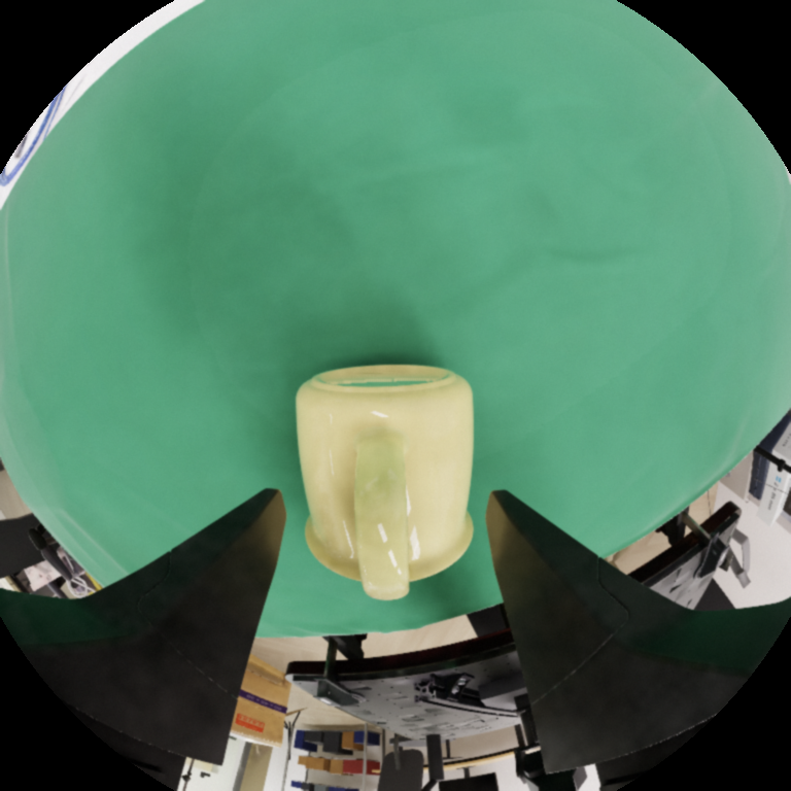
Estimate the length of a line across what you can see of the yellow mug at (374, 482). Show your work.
Actual size: about 7.6 cm
Edges: (302, 482), (470, 482)
Size in pixels = 470 - 302 = 168 px
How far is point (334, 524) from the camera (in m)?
0.127
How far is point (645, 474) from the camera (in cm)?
22.4
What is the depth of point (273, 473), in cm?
21.0
